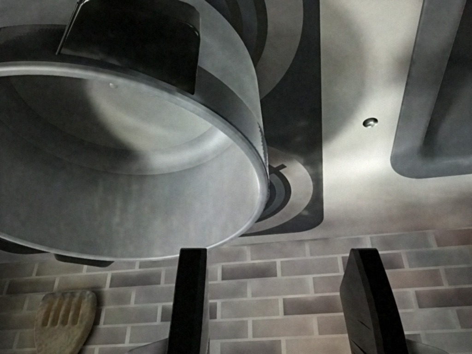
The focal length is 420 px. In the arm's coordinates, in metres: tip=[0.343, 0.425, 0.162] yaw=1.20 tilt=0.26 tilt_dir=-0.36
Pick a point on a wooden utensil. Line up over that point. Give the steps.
Wooden utensil: at (60, 312)
Going straight down, the gripper lands at: (261, 46)
Error right in the picture ≈ -0.144 m
Error up in the picture ≈ -0.209 m
Picture right, in the arm's axes = (cos(yaw), sin(yaw)) = (cos(1.20), sin(1.20)) = (0.362, 0.932)
Picture up, in the arm's axes = (-sin(yaw), cos(yaw)) = (-0.932, 0.362)
Move = error right × picture right + error up × picture up = -0.144 × (0.362, 0.932) + (-0.209) × (-0.932, 0.362) = (0.143, -0.210) m
New position = tip + move = (0.343, 0.425) + (0.143, -0.210) = (0.486, 0.215) m
Length of the move = √(0.143² + (-0.210)²) = 0.254 m
Lined up to begin with (within 0.02 m)? 0.254 ≥ 0.02, so no
